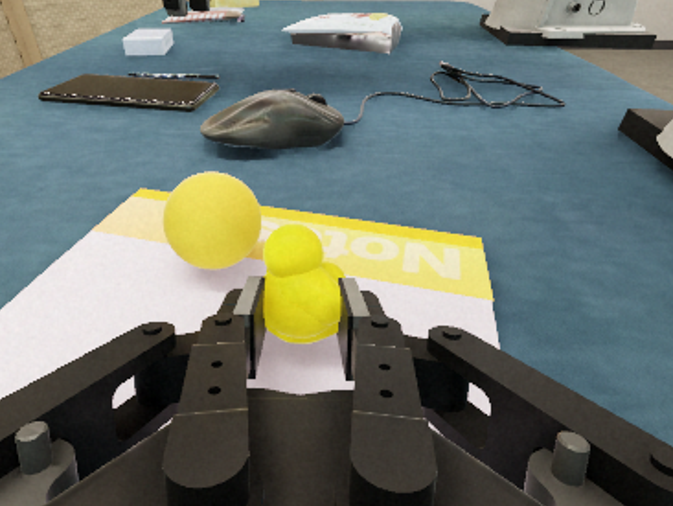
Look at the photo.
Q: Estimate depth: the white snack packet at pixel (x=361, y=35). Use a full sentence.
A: In this image, the depth of the white snack packet at pixel (x=361, y=35) is roughly 22 inches.
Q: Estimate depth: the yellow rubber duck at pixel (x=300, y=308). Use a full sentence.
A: In this image, the depth of the yellow rubber duck at pixel (x=300, y=308) is roughly 6 inches.
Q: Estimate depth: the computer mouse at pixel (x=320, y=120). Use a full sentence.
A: In this image, the depth of the computer mouse at pixel (x=320, y=120) is roughly 12 inches.
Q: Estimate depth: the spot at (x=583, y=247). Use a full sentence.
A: In this image, the depth of the spot at (x=583, y=247) is roughly 9 inches.
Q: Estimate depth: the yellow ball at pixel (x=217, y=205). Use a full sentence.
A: In this image, the depth of the yellow ball at pixel (x=217, y=205) is roughly 7 inches.
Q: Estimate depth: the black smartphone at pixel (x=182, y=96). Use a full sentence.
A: In this image, the depth of the black smartphone at pixel (x=182, y=96) is roughly 15 inches.
